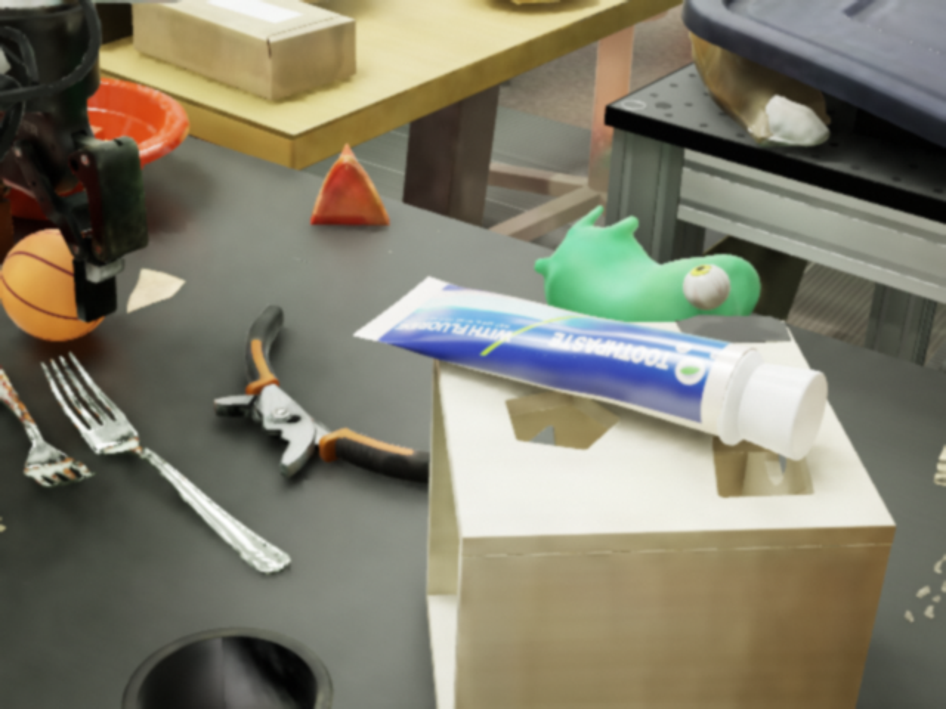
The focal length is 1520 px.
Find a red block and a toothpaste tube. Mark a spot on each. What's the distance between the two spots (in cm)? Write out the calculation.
Red block: pixel (348, 204), depth ~ 98.8 cm
Toothpaste tube: pixel (470, 327), depth ~ 55.9 cm
Offset in the image plane ~ 11.9 cm
Depth offset = 98.8 - 55.9 = 42.9 cm
Straight-line distance = sqrt(offset in the image plane**2 + depth offset**2) = sqrt(11.9**2 + 42.9**2) = 44.5 cm
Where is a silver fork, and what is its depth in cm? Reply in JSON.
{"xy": [40, 452], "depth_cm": 74.8}
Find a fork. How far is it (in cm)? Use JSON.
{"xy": [111, 435], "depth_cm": 76.5}
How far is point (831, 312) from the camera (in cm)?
247.8
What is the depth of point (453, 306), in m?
0.576
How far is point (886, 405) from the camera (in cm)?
82.5
